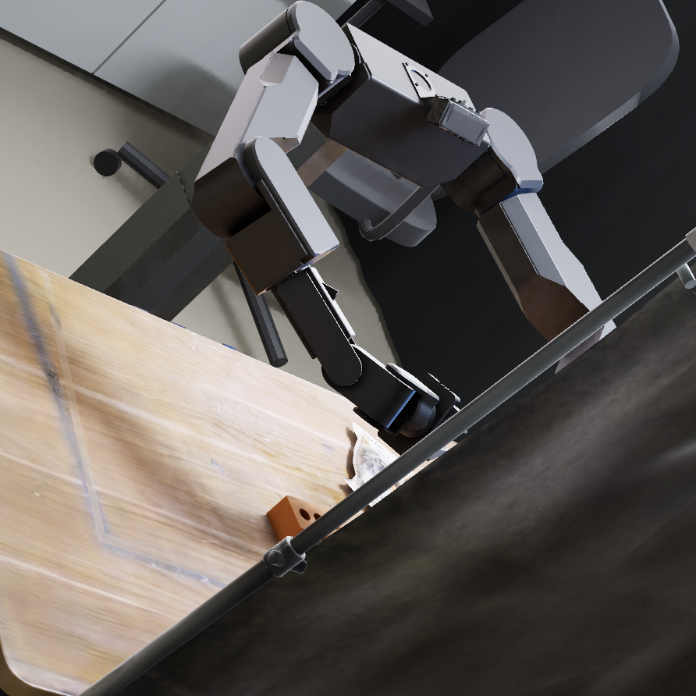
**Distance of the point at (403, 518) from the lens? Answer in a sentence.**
The distance between the lens and the point at (403, 518) is 2.71 meters.

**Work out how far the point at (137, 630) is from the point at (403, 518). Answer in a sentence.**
A straight line from the point at (137, 630) to the point at (403, 518) would be 0.48 meters long.

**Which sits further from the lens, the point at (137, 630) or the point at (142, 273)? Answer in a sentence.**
Of the two, the point at (142, 273) and the point at (137, 630), the farther is the point at (142, 273).

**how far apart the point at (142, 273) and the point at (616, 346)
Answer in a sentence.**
The direct distance between the point at (142, 273) and the point at (616, 346) works out to 1.49 meters.

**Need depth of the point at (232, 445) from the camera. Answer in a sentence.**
From where the picture was taken, the point at (232, 445) is about 3.52 meters away.

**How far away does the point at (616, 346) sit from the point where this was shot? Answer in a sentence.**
Judging by eye, the point at (616, 346) is 2.62 meters from the camera.

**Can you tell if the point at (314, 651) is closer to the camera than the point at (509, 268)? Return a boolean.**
True

